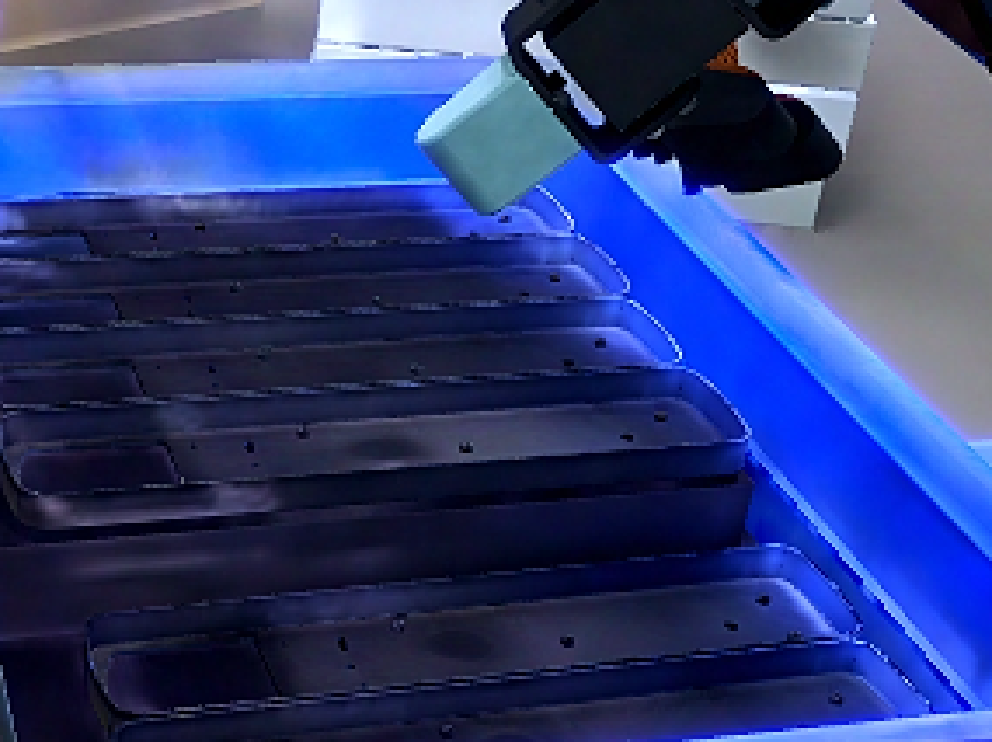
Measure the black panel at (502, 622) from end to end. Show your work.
Real size ~ 35.0 cm
Edge pixels: (83, 677), (831, 580)
Size in pixels = sqrt((831 - 83)**2 + (677 - 580)**2) = 754 px
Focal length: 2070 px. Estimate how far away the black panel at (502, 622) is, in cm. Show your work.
Depth = focal length * real size / size in pixels = 2070 * 35.0 / 754 = 96.1 cm
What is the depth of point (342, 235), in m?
1.140
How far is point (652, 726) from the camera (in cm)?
86.6
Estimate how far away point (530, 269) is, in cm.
111.7
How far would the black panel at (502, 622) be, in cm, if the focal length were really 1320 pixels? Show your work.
Depth = focal length * real size / size in pixels = 1320 * 35.0 / 754 = 61.3 cm
